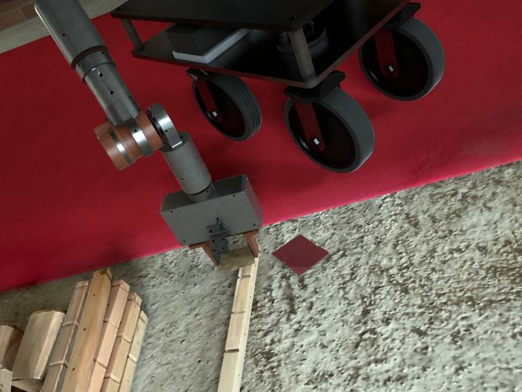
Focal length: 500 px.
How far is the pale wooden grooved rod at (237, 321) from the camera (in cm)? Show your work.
Actual size ≈ 3.3 cm
Edges: (229, 320), (249, 323)
Size in pixels = √((249 − 229)² + (323 − 320)²) = 20 px
Depth = focal length × actual size / size in pixels = 500 × 3.3 / 20 = 82.5 cm
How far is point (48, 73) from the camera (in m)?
2.121
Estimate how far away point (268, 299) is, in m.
0.849
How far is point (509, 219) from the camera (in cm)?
80.9
